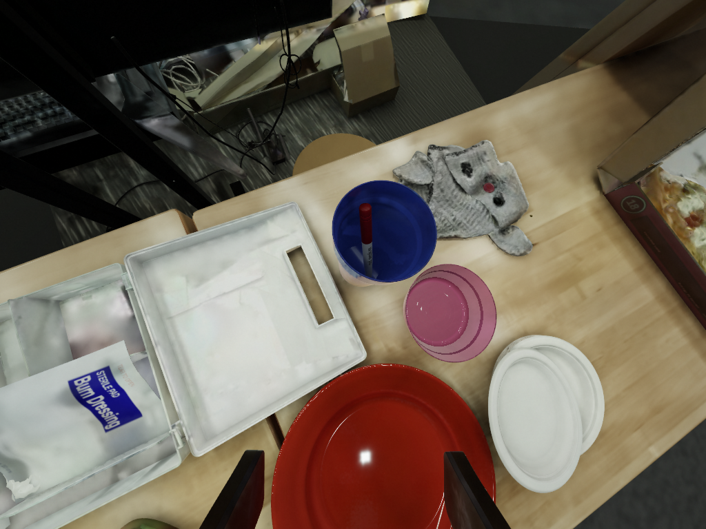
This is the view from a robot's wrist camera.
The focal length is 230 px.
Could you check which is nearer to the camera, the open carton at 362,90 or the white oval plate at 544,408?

The white oval plate

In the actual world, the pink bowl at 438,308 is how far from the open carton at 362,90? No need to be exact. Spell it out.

One hundred forty-five centimetres

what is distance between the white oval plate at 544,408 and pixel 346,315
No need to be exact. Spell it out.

Twenty-nine centimetres

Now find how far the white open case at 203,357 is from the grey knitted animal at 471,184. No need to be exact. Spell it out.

Forty-five centimetres

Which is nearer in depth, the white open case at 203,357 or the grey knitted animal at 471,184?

The white open case

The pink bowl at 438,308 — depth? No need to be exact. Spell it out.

Thirty-three centimetres

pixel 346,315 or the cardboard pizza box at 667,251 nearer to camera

Pixel 346,315

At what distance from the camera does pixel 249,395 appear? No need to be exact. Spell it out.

Twenty-eight centimetres

